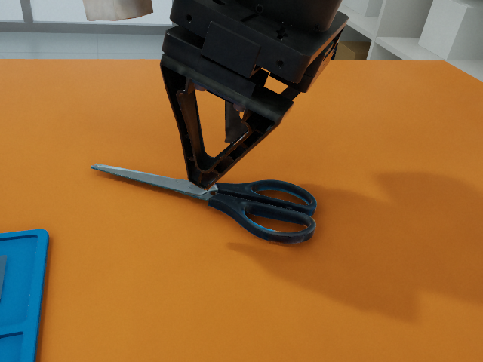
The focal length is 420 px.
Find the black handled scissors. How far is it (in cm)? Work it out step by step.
Pixel: (239, 203)
Edge pixels: (92, 165), (314, 220)
Size in the image = √((314 − 92)² + (220 − 165)²) = 229 px
Actual size ≈ 16.4 cm
Distance from the camera = focal length × actual size ÷ size in the image = 420 × 16.4 ÷ 229 = 30.1 cm
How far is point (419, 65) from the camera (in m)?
0.60
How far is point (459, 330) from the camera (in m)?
0.23
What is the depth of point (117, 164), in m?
0.32
